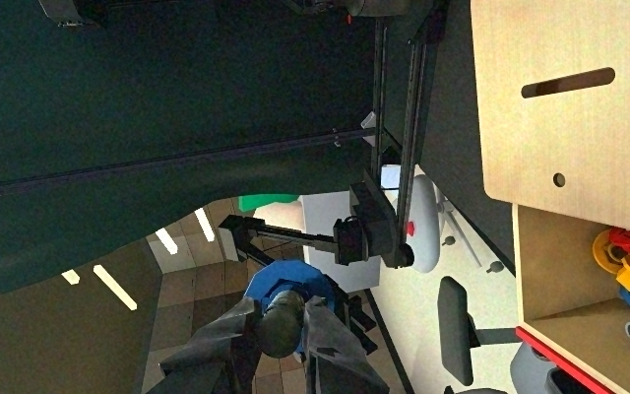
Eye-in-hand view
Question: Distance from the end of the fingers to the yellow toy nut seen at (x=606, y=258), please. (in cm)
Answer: The distance separating the yellow toy nut seen at (x=606, y=258) from the fingertips is 26.7 cm.

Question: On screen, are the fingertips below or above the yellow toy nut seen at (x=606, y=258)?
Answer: The fingertips appear below the yellow toy nut seen at (x=606, y=258) in the image.

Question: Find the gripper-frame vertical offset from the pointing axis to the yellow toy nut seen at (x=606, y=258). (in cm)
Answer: The up/down offset of the yellow toy nut seen at (x=606, y=258) from the tool axis, in the tool frame, is 6.4 cm down.

